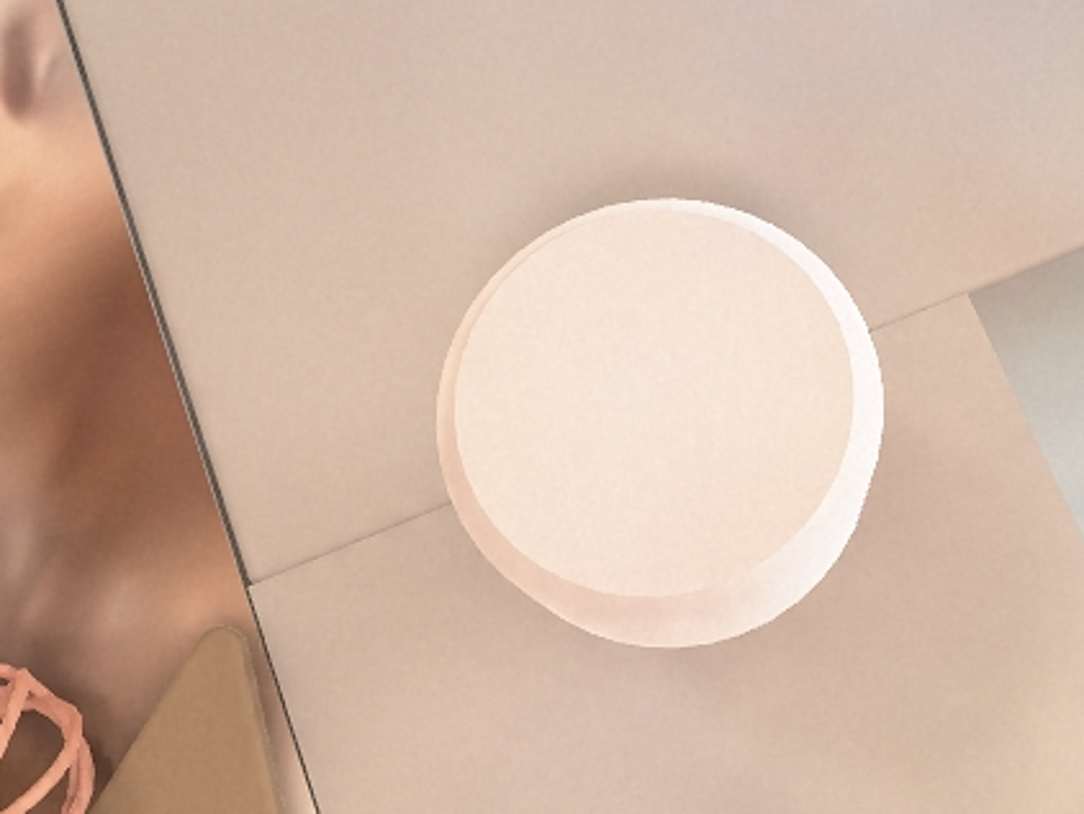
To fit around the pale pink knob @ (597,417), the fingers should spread 0.073 metres.
